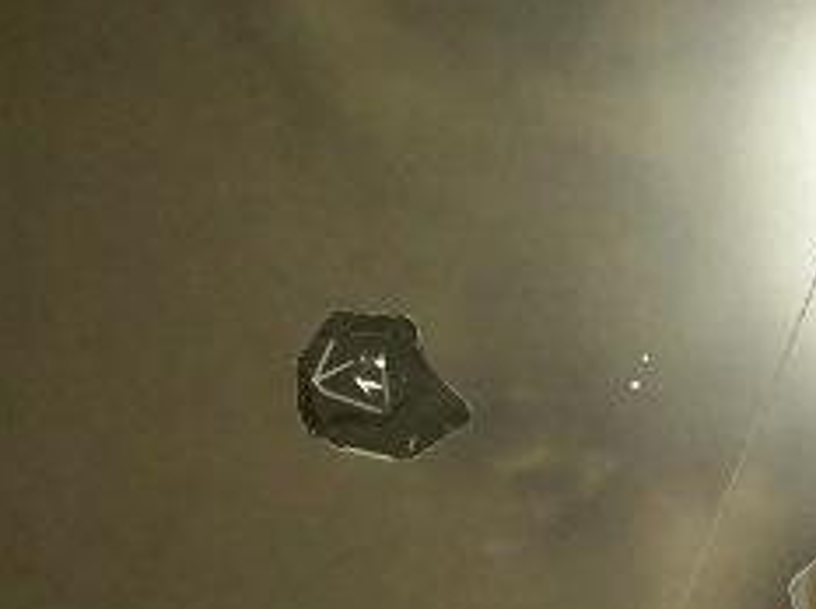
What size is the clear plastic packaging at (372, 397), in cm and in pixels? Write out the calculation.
True size ≈ 4.9 cm
Opposite edges: (324, 322), (411, 457)
Size in the image = sqrt((411 - 324)^2 + (457 - 322)^2) = 161 px
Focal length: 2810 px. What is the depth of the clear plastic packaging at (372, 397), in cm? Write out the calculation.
Distance from the camera = focal length * true size / size in the image = 2810 * 4.9 / 161 = 85.5 cm
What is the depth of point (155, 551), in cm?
83.7
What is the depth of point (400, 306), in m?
0.854
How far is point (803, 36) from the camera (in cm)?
87.8
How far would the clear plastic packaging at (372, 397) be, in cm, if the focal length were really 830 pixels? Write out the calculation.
Distance from the camera = focal length * true size / size in the image = 830 * 4.9 / 161 = 25.3 cm
